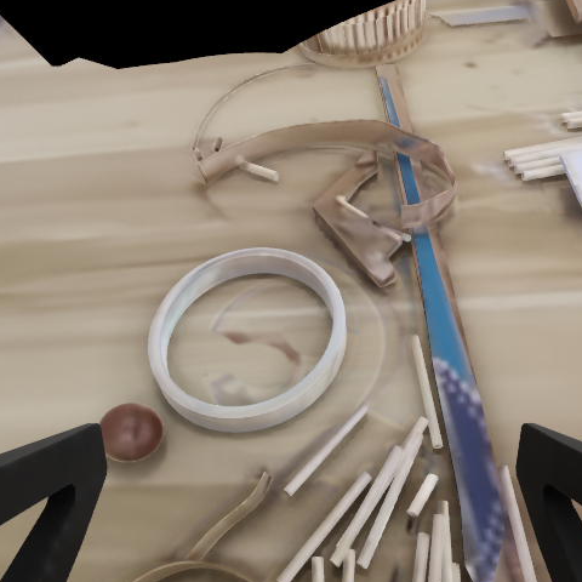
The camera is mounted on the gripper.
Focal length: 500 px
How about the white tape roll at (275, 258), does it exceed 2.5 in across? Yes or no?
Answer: Yes
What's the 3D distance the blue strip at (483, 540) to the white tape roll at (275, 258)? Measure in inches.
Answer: Roughly 6.0 in in a straight line.
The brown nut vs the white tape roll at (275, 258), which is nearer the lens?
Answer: The brown nut is closer.
